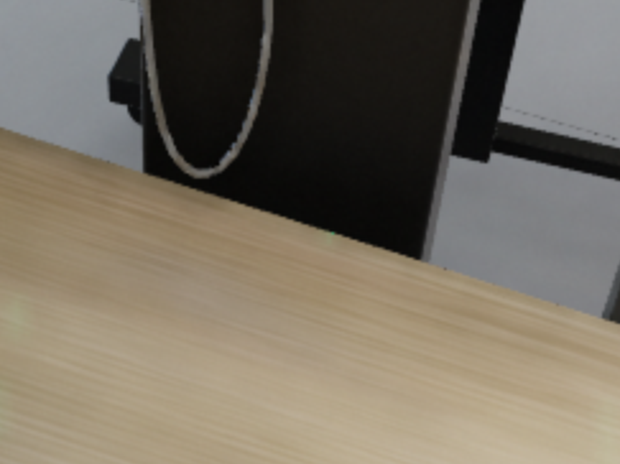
<question>What's the range from the camera to the spot at pixel (149,378) (centimetres)?</question>
<answer>34.5 centimeters.</answer>
<question>How much distance separates the camera from the spot at pixel (511,432) (centimetres)?</question>
<answer>34.0 centimeters.</answer>
<question>How far back from the lens is the spot at pixel (90,202) (centimetres)?</question>
<answer>38.1 centimeters.</answer>
<question>Along the viewing direction, how far away is the spot at pixel (396,342) (centimetres)?</question>
<answer>35.6 centimeters.</answer>
<question>Camera-to-spot at pixel (47,246) range (centimetres)?</question>
<answer>37.0 centimeters.</answer>
<question>How far off is the spot at pixel (57,378) from whoever took this picture (centimetres)?</question>
<answer>34.3 centimeters.</answer>
<question>The spot at pixel (463,368) — depth (centimetres)?</question>
<answer>35.2 centimeters.</answer>
